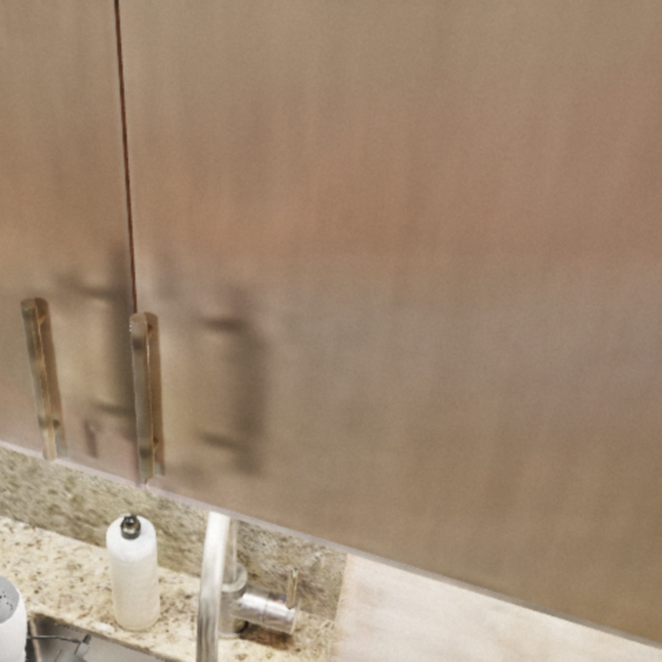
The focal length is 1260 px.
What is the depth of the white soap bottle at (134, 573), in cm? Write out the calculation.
True span: about 5.9 cm
Edges: (110, 576), (157, 572)
Apparent span = sqrt((157 - 110)^2 + (576 - 572)^2) = 47 px
Depth = focal length * true span / apparent span = 1260 * 5.9 / 47 = 158.2 cm
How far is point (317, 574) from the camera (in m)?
1.610
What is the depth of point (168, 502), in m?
1.621
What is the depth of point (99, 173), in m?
0.854
